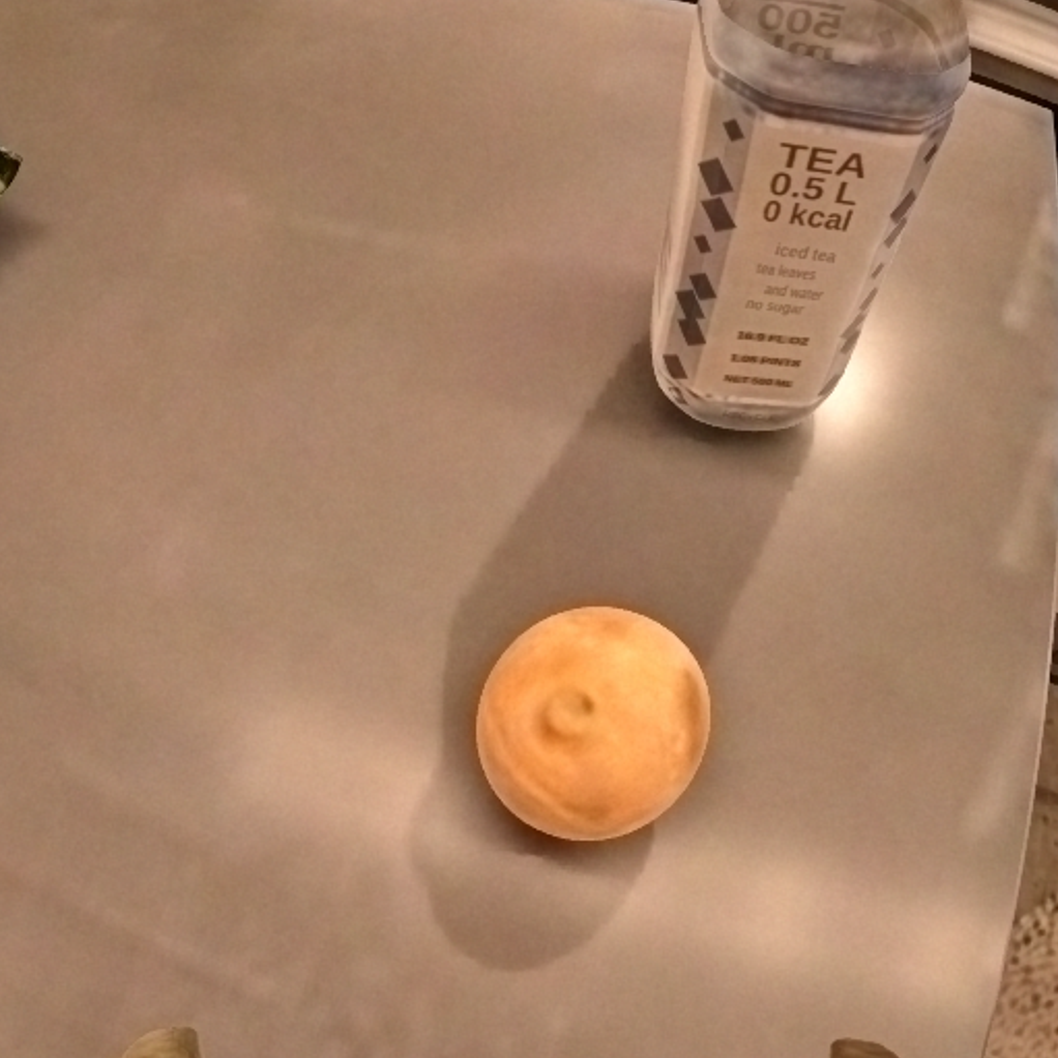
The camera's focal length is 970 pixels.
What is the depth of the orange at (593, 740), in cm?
22.8
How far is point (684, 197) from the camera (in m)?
0.23
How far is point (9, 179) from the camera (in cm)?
31.3
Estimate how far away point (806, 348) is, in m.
0.26
